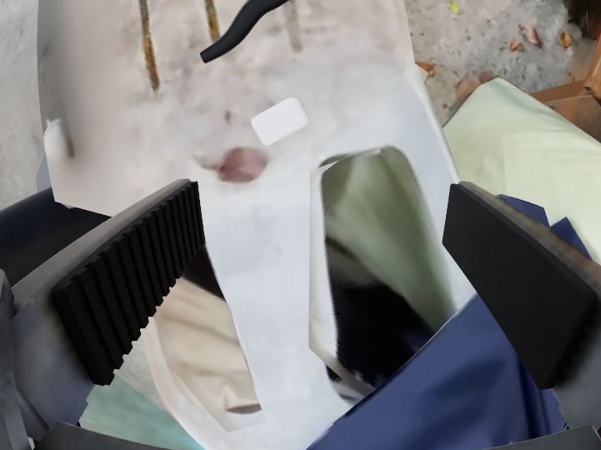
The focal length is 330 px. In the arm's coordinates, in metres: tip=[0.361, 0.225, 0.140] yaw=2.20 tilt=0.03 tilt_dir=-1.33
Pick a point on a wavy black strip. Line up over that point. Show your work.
Wavy black strip: at (259, 0)
Going straight down, the gripper lands at: (329, 144)
Offset right in the picture ≈ -0.056 m
Offset up in the picture ≈ 0.124 m
Picture right, in the arm's axes = (cos(yaw), sin(yaw)) = (cos(2.20), sin(2.20)) = (-0.589, 0.808)
Picture up, in the arm's axes = (-sin(yaw), cos(yaw)) = (-0.808, -0.589)
Move = offset right · picture right + offset up · picture up = -0.056 · (-0.589, 0.808) + 0.124 · (-0.808, -0.589) = (-0.067, -0.118) m
Target = tip + move = (0.361, 0.225) + (-0.067, -0.118) = (0.294, 0.107) m
Length of the move = √((-0.067)² + (-0.118)²) = 0.136 m
Lined up before moving (within 0.02 m)? 0.136 ≥ 0.02, so no
